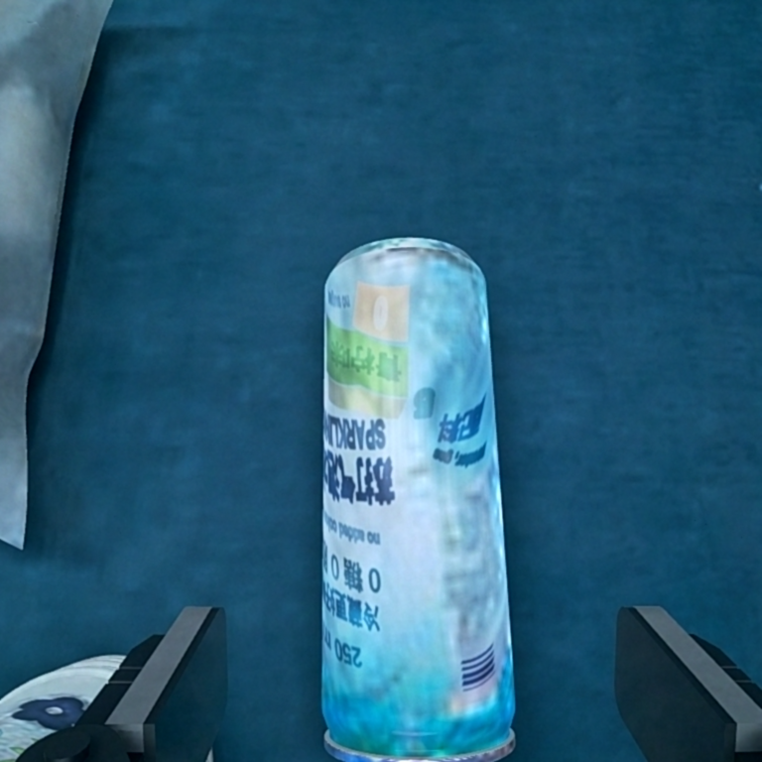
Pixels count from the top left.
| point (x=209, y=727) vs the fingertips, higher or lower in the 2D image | lower |
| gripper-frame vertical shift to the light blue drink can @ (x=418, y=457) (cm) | 3 up |
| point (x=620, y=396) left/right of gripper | right |
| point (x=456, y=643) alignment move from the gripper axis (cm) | 1 right / 2 down |
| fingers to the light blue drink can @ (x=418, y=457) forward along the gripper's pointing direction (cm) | 5 |
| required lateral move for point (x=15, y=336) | left |
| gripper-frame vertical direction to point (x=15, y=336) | up |
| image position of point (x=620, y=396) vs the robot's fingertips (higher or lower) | higher |
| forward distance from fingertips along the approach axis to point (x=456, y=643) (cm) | 3 |
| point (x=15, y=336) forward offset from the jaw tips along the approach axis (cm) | 10 |
